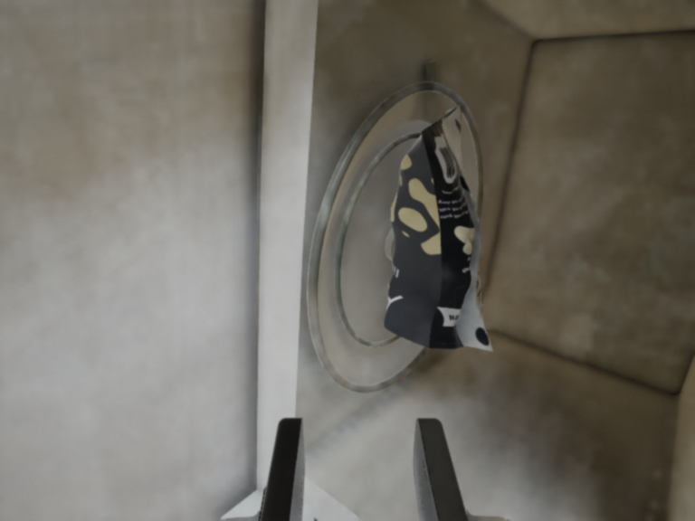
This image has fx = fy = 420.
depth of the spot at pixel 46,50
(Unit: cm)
17.9
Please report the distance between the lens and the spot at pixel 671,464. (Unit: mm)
330
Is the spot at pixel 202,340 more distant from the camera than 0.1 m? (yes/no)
Yes.
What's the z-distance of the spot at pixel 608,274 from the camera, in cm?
44.6
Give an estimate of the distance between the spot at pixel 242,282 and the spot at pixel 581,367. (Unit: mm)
393
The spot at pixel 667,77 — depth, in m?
0.386
